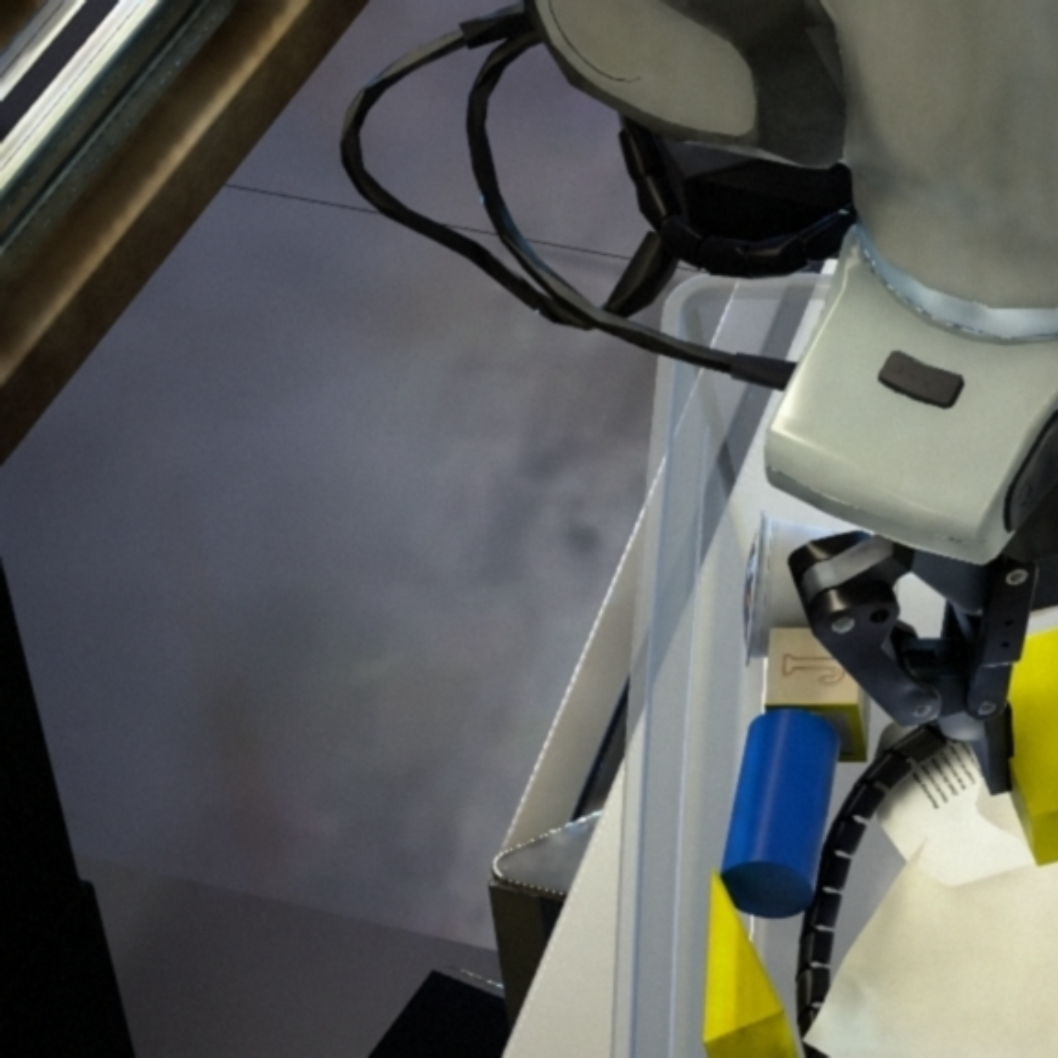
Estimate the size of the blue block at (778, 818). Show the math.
Actual size ≈ 6.6 cm
Edge pixels: (760, 918), (798, 709)
Size in the image = sqrt((798 - 760)^2 + (918 - 709)^2) = 212 px
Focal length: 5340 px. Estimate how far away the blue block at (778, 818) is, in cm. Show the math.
Depth = focal length * actual size / size in the image = 5340 * 6.6 / 212 = 166.2 cm
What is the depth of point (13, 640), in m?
1.912
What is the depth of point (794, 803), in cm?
161.8
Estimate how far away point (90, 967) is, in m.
2.057
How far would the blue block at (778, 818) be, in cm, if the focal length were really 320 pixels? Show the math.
Depth = focal length * actual size / size in the image = 320 * 6.6 / 212 = 10.0 cm
